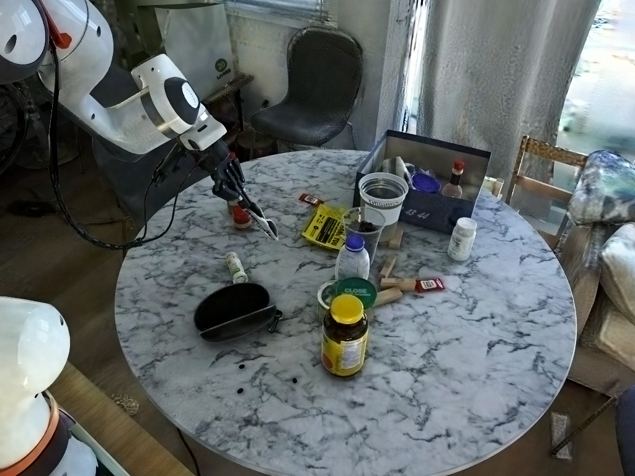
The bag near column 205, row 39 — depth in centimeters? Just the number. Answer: 226.7
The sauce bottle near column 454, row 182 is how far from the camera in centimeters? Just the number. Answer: 114.5
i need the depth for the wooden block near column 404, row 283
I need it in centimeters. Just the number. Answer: 102.0
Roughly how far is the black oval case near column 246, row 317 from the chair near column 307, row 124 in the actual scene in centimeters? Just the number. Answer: 160.1
